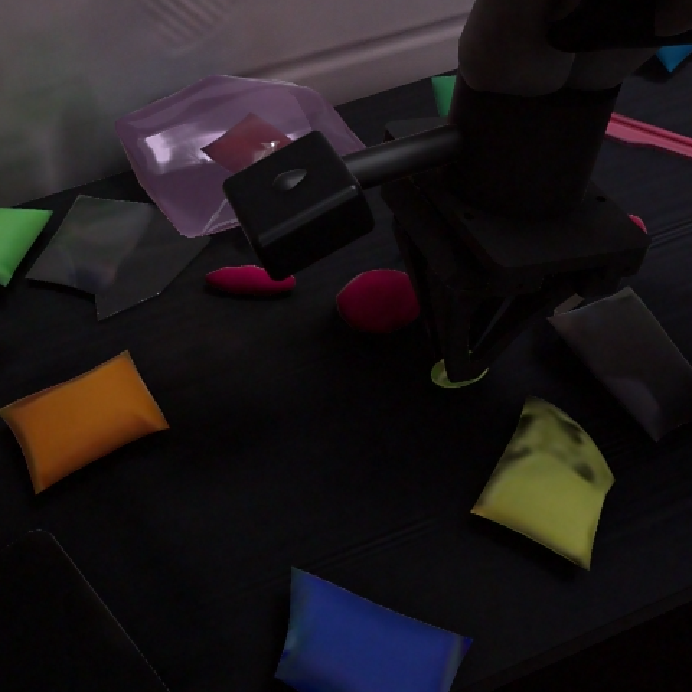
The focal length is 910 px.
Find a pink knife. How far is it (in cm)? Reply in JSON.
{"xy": [649, 140], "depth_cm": 54.0}
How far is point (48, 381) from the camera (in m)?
0.463
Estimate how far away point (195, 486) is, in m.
0.410
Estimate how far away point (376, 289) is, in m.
0.454
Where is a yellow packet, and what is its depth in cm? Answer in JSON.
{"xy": [547, 483], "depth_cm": 37.0}
